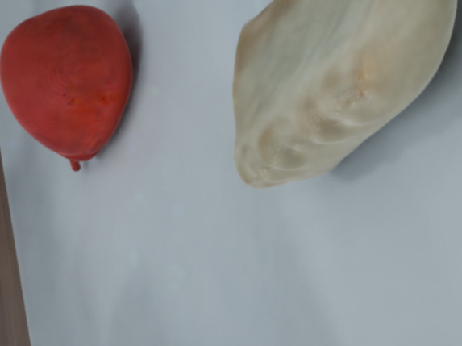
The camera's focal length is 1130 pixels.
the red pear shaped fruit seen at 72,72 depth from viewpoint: 0.60 meters
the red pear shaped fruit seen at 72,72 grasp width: 0.08 meters
